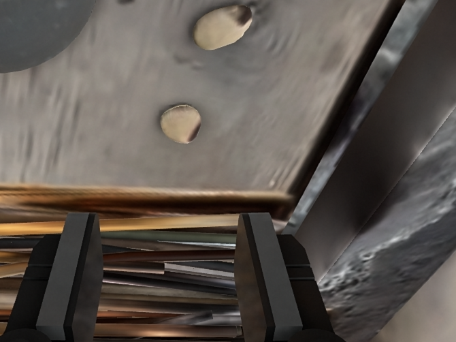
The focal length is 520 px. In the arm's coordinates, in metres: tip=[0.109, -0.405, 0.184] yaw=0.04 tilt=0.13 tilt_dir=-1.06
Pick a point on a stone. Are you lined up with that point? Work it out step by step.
Stone: at (235, 19)
Going straight down, the gripper lands at: (150, 27)
Error right in the picture ≈ 0.033 m
Error up in the picture ≈ 0.007 m
Picture right, in the arm's axes = (cos(yaw), sin(yaw)) = (cos(0.04), sin(0.04)) = (0.999, 0.040)
Picture up, in the arm's axes = (-sin(yaw), cos(yaw)) = (-0.040, 0.999)
Move = error right × picture right + error up × picture up = 0.033 × (0.999, 0.040) + 0.007 × (-0.040, 0.999) = (0.033, 0.008) m
Goal = tip + move = (0.109, -0.405) + (0.033, 0.008) = (0.142, -0.397) m
Distance to move = √(0.033² + 0.008²) = 0.034 m
Lined up (within 0.02 m)? 0.034 ≥ 0.02, so no
